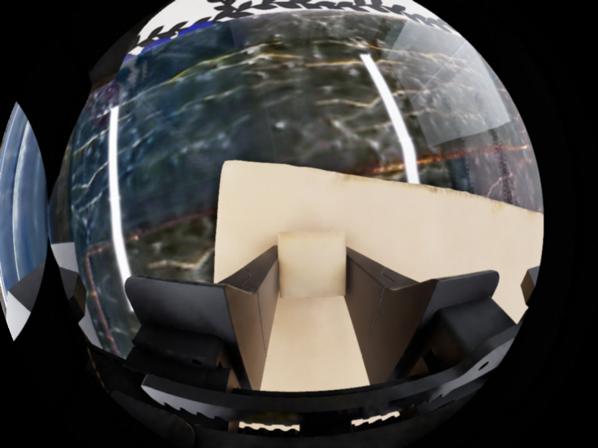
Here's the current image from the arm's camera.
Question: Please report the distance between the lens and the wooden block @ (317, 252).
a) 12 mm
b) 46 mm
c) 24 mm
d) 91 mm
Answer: d)

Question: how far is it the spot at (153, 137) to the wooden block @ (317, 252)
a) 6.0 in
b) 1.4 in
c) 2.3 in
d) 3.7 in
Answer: a)

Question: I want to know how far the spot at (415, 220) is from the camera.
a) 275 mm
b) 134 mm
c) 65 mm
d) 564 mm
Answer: b)

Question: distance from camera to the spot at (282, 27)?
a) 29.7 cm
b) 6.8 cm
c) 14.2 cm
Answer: c)

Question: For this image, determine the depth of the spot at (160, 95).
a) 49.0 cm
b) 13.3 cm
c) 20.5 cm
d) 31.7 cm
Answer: b)

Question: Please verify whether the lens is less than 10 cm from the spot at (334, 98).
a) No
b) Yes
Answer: a)

